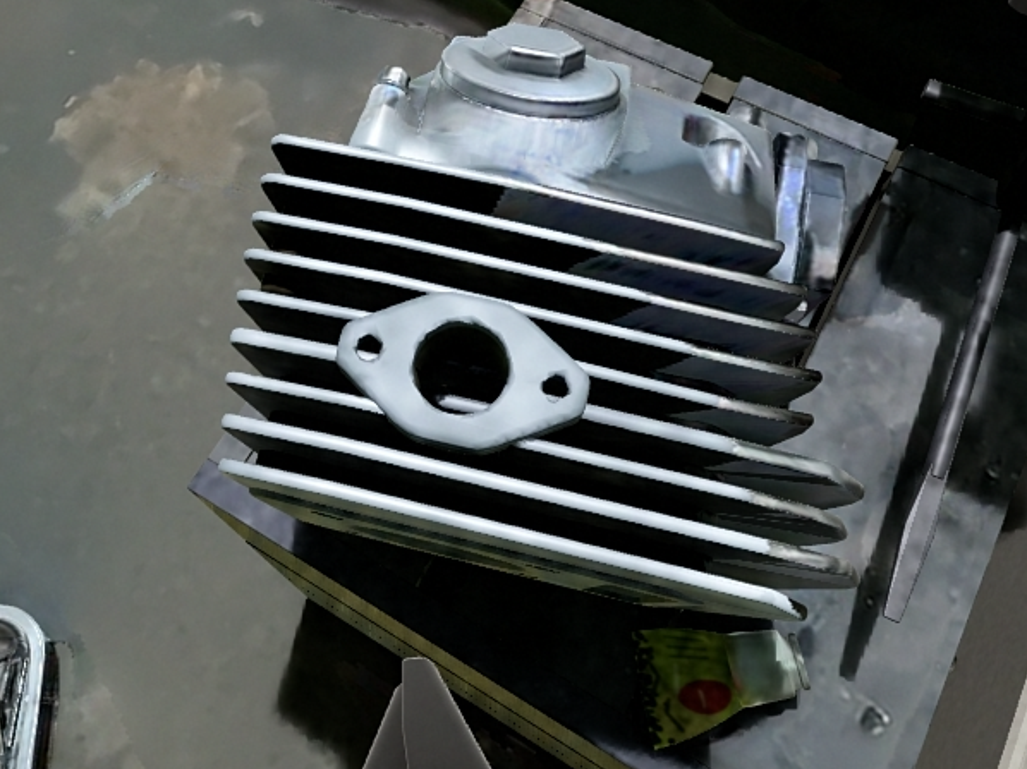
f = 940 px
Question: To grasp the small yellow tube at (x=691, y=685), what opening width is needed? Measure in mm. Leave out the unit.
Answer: 33

